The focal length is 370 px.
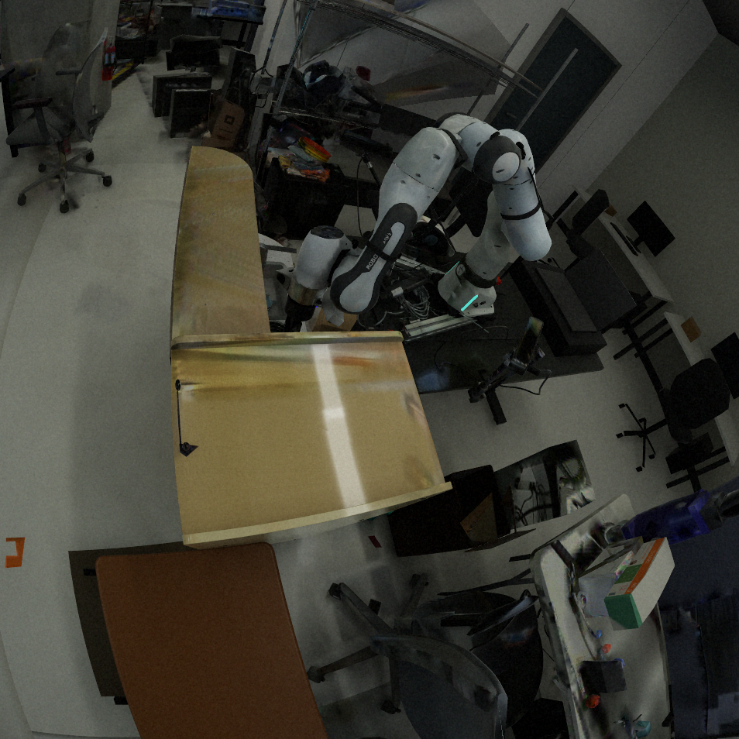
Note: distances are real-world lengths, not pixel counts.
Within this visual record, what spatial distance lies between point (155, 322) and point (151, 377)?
0.291 m

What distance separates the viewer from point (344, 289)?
0.710 meters

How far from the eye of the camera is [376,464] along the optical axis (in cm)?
51.8

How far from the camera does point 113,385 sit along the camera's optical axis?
1.300m

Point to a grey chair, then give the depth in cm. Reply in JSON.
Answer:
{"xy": [79, 114], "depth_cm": 120.6}

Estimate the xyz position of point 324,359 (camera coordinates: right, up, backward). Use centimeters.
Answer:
(-7.1, 1.6, -57.0)

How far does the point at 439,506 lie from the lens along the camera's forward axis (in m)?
1.186

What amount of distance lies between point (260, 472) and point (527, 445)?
1.977 m

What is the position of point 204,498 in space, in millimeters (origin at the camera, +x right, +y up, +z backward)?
(-201, -159, -401)

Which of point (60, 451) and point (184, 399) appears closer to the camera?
point (184, 399)

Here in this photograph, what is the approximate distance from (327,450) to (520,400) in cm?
200.7

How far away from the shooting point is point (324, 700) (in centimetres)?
101.1

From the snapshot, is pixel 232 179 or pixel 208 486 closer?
pixel 208 486

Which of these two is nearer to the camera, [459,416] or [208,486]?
[208,486]

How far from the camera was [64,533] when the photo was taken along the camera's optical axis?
3.095 feet

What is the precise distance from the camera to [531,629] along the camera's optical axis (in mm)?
739

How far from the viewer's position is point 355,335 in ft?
1.947

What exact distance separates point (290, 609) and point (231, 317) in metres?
1.172
